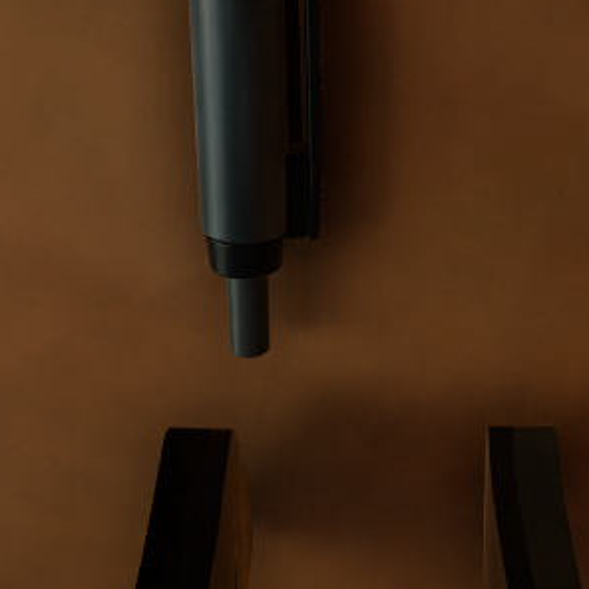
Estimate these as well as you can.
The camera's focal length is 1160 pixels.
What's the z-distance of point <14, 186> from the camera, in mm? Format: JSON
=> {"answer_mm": 125}
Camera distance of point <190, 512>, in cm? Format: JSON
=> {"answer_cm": 11.6}
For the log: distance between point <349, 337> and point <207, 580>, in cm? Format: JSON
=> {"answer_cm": 3.1}
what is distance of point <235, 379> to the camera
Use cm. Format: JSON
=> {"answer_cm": 13.3}
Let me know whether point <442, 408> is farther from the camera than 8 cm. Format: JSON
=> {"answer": true}
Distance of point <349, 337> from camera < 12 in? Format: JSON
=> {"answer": true}
